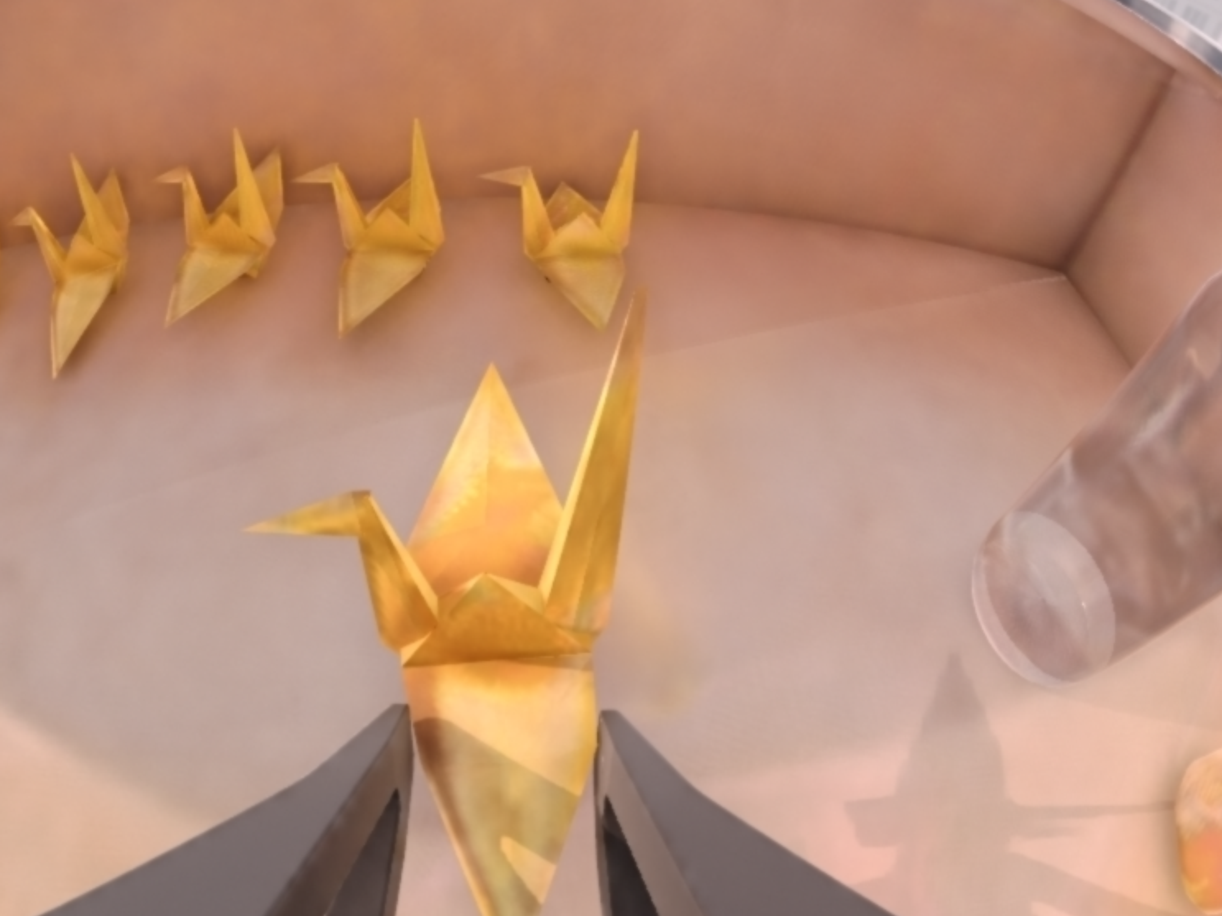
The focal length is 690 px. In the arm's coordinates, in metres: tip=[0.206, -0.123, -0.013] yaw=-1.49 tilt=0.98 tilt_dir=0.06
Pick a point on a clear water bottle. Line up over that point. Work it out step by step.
Clear water bottle: at (1084, 582)
Going straight down, the gripper lands at: (498, 788)
Error right in the image ≈ 0.154 m
Error up in the image ≈ 0.035 m
Image right, in the arm's axes = (cos(yaw), sin(yaw)) = (cos(-1.49), sin(-1.49)) = (0.081, -0.997)
Image up, in the arm's axes = (-sin(yaw), cos(yaw)) = (0.997, 0.081)
Move = error right × image right + error up × image up = 0.154 × (0.081, -0.997) + 0.035 × (0.997, 0.081) = (0.047, -0.151) m
New position = tip + move = (0.206, -0.123) + (0.047, -0.151) = (0.253, -0.274) m
Distance to move = √(0.047² + (-0.151)²) = 0.158 m
Lined up to begin with (within 0.02 m)? 0.158 ≥ 0.02, so no
